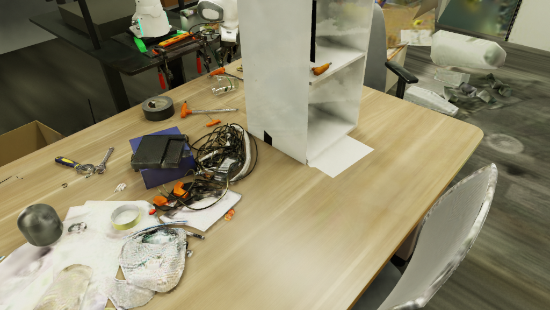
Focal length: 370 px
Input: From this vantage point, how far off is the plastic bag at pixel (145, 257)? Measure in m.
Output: Around 0.974 m.
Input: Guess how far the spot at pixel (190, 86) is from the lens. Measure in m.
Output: Around 1.731 m.
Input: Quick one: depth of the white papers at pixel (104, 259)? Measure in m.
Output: Around 0.985 m.
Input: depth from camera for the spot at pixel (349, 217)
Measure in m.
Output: Around 1.083 m.
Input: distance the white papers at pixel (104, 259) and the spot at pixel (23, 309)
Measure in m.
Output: Around 0.201 m.
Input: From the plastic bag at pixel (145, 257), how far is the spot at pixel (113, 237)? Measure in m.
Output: Around 0.141 m.
